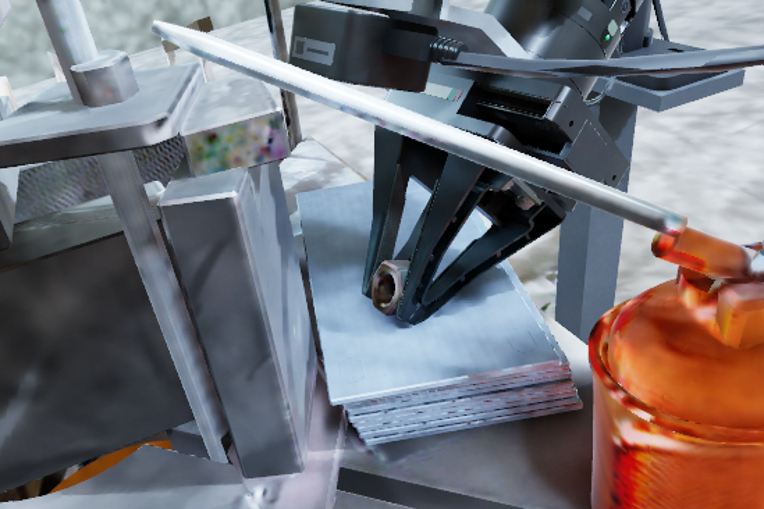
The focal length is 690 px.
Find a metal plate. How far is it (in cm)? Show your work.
Position in the image: (540, 385)
Edge pixels: (349, 419), (573, 381)
Span in pixels = sqrt((573 - 349)**2 + (419 - 381)**2) = 227 px
Physical span ~ 9.3 cm
Depth = focal length * physical span / span in pixels = 690 * 9.3 / 227 = 28.3 cm
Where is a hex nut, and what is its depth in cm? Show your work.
Position in the image: (390, 273)
Edge pixels: (382, 312), (392, 260)
Span in pixels = sqrt((392 - 382)**2 + (312 - 260)**2) = 53 px
Physical span ~ 2.4 cm
Depth = focal length * physical span / span in pixels = 690 * 2.4 / 53 = 31.2 cm
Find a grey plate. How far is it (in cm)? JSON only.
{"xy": [522, 292], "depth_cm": 32.2}
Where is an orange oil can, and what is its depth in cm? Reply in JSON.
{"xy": [658, 408], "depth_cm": 19.6}
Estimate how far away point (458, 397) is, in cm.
28.7
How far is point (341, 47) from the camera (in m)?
0.24
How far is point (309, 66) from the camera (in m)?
0.25
